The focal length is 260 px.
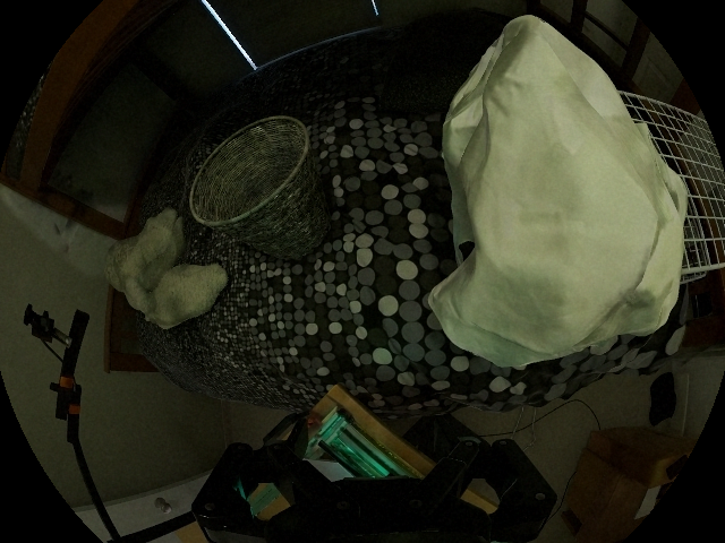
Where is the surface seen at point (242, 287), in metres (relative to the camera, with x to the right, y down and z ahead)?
(-0.326, 0.045, 0.654)

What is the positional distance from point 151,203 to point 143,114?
2.320 ft

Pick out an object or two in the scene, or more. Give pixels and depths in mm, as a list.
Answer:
- white cloth (564, 242): 117 mm
- wicker basket (248, 227): 422 mm
- cream fleece blanket (190, 287): 652 mm

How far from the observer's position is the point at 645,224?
84 mm

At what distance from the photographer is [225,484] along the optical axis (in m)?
0.070

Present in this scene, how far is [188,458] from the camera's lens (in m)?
0.988

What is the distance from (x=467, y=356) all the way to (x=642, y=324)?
16.09 inches

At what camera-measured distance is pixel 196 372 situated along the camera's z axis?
2.449 feet

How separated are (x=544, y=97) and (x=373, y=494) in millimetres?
223

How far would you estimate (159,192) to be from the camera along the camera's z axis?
2.753ft

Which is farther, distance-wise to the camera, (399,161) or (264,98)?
(264,98)

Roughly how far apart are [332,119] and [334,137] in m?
0.085

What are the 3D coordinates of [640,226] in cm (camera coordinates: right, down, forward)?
(16.2, -2.6, 8.6)

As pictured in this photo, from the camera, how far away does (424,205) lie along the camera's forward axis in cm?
57.7

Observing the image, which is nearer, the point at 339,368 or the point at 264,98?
the point at 339,368

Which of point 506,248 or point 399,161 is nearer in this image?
point 506,248

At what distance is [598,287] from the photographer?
0.110 m

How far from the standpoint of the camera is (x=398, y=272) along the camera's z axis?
547mm
